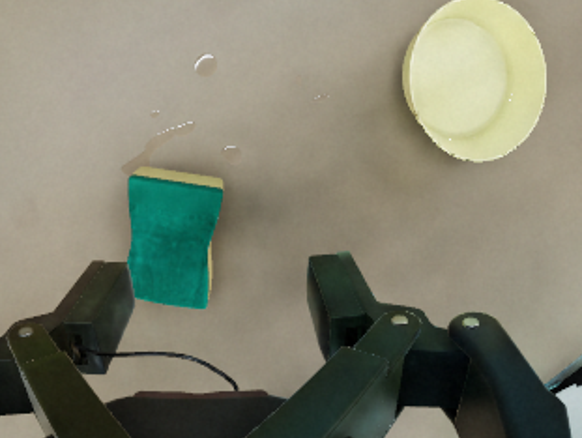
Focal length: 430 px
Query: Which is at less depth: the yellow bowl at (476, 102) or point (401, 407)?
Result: point (401, 407)
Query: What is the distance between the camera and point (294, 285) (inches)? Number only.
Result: 14.4
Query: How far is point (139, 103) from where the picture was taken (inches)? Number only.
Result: 11.9
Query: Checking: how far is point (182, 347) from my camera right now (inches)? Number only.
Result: 14.8
